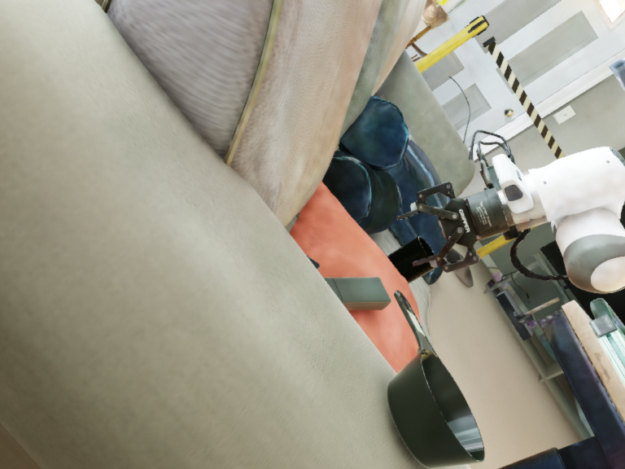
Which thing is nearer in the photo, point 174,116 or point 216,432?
point 216,432

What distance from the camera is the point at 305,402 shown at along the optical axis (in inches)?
15.33

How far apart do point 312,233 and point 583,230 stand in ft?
1.332

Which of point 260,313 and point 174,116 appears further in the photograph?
point 174,116

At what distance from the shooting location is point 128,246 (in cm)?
34.6

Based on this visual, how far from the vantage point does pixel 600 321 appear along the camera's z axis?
1.199m

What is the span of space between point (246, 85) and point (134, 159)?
0.100 meters

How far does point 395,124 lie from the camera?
125.1 cm

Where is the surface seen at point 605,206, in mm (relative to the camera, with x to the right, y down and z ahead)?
(453, -43, 917)

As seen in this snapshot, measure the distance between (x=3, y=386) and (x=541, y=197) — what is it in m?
0.775

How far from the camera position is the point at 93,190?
0.341 metres

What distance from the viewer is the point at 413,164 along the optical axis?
67.25 inches

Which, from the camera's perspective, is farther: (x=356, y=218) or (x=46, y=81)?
(x=356, y=218)

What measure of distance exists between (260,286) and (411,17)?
1.768 metres

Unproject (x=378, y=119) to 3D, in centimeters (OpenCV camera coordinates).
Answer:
(13.9, -24.5, 123.9)

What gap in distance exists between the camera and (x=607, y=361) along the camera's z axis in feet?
3.737

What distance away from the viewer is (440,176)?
2226mm
